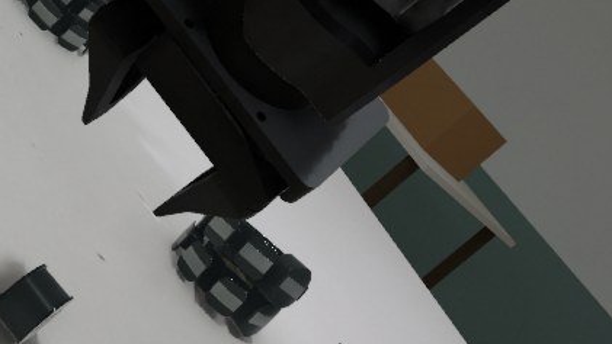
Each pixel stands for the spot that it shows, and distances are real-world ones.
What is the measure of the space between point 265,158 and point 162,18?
0.06m

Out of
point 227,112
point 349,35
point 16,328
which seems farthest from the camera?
point 16,328

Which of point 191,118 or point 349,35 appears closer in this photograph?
point 349,35

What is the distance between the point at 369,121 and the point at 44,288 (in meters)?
0.16

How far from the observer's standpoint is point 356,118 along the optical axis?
0.37 metres

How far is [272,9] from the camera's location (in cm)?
30.9

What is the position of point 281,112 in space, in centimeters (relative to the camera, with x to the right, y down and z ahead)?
(-0.9, -2.1, 34.7)

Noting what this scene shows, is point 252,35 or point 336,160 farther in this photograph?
point 336,160

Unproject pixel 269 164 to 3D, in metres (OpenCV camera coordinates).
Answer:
(-0.013, -0.003, 0.355)

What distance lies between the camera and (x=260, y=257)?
0.63 metres

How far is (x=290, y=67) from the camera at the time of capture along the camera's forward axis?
12.56 inches

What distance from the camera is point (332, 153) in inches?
13.98

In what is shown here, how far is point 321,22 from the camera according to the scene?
0.997 feet

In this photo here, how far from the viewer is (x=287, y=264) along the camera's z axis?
0.64 meters

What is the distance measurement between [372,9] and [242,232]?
347mm

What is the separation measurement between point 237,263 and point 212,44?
31.0cm

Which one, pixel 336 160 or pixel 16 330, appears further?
pixel 16 330

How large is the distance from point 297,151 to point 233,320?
13.39 inches

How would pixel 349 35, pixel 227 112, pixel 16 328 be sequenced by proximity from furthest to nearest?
1. pixel 16 328
2. pixel 227 112
3. pixel 349 35

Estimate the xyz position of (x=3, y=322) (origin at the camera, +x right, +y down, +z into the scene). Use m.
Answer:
(-0.128, 0.064, 0.420)

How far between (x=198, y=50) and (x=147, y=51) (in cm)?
2.2

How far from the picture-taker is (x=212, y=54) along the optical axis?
33.8cm

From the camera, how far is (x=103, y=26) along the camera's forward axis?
0.35 m
